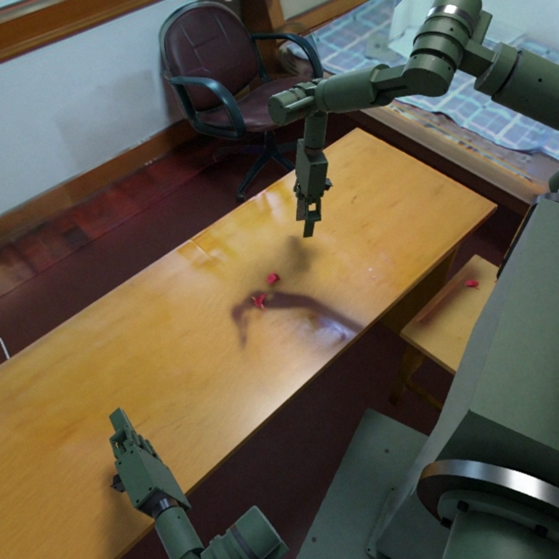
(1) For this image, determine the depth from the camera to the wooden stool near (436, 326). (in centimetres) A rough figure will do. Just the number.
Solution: 146
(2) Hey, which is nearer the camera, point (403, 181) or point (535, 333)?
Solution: point (535, 333)
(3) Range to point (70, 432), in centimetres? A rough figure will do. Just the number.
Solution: 101
